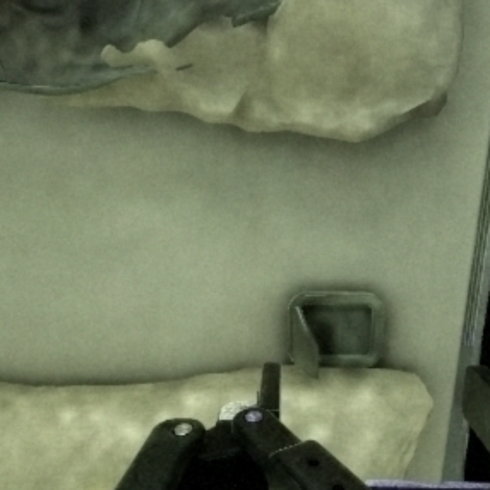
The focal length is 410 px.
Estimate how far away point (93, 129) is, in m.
0.21
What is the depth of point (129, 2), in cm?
14.9
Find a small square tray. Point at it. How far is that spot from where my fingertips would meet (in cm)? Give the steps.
Where the fingertips would meet: at (370, 379), depth: about 17.0 cm
Small square tray: at (333, 338), depth: about 23.4 cm
Ahead = object depth - fingertip depth = 23.4 - 17.0 = 6.4 cm
Right of the fingertips: about -0.9 cm
Down from the fingertips: about -0.9 cm
Distance = sqrt(ahead^2 + right^2 + down^2) = sqrt(6.4^2 + (-0.9)^2 + (-0.9)^2) = 6.5 cm
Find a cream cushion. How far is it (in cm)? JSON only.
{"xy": [271, 76], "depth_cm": 16.3}
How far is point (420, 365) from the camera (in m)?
0.24
